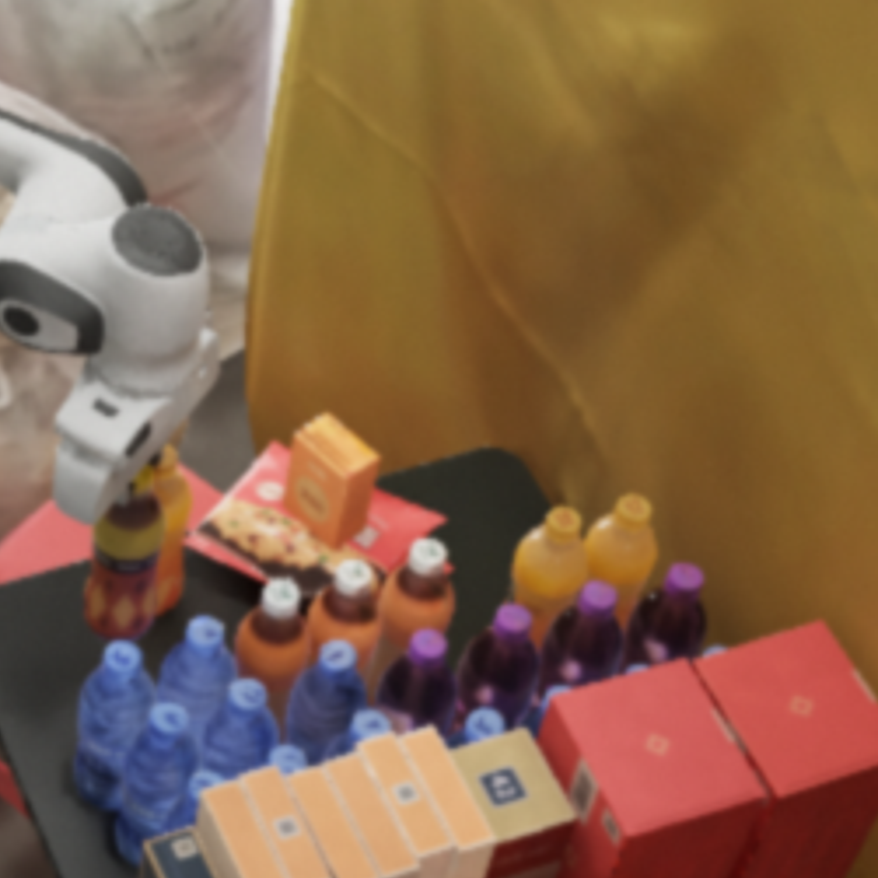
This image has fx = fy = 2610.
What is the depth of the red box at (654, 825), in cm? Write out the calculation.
Actual size ≈ 13.9 cm
Edge pixels: (574, 831), (754, 819)
Size in pixels = √((754 - 574)² + (831 - 819)²) = 180 px
Depth = focal length · actual size / size in pixels = 2610 · 13.9 / 180 = 201.6 cm
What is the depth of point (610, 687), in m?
2.069
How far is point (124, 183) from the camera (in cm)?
206.3
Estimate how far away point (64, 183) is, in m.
2.044
